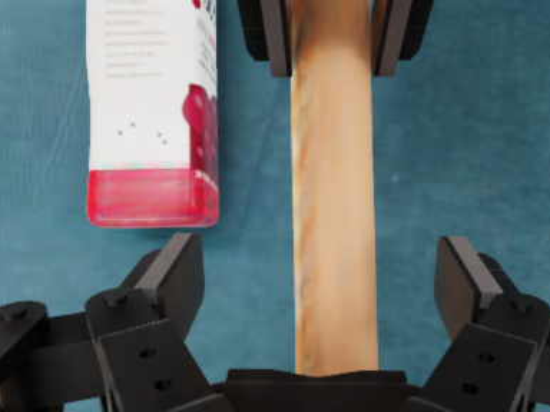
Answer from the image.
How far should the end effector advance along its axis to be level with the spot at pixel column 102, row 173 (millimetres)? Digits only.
102
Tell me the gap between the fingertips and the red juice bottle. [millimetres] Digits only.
142
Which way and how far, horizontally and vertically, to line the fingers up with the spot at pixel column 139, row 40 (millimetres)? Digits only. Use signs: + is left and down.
[90, -61]
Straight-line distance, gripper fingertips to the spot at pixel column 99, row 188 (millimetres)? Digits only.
147
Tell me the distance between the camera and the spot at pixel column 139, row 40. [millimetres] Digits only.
259
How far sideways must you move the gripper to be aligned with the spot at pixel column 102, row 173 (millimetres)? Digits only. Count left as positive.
107
